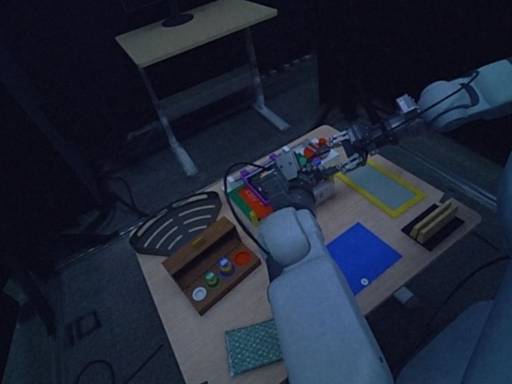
Does a 7 cm opening suffice to grasp the wooden holder at [444, 223] across its width?
no

Next: overall length of the wooden holder at [444, 223]. Use centimeters. Digits only.
13.8

Depth reading at the case? Use centimeters. Digits only.
75.2

